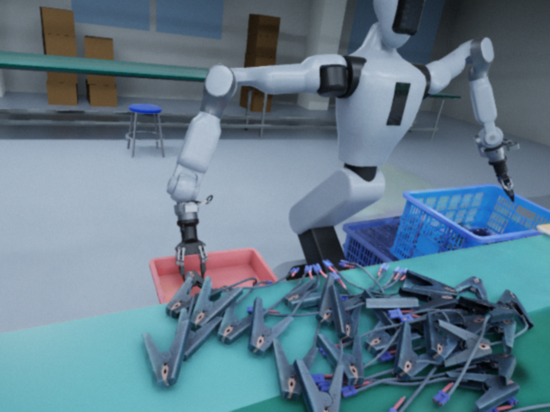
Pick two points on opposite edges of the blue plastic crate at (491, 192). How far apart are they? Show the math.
Physical size ≈ 66.4 cm
Edges: (398, 226), (532, 202)
Apparent size = √((532 − 398)² + (226 − 202)²) = 136 px
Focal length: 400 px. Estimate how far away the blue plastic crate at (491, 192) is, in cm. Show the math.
Distance = focal length × physical size / apparent size = 400 × 66.4 / 136 = 195.3 cm
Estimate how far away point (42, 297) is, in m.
1.916
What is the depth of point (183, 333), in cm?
70.9
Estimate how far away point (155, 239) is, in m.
2.537
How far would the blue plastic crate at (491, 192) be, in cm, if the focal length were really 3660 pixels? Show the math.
Distance = focal length × physical size / apparent size = 3660 × 66.4 / 136 = 1786.9 cm
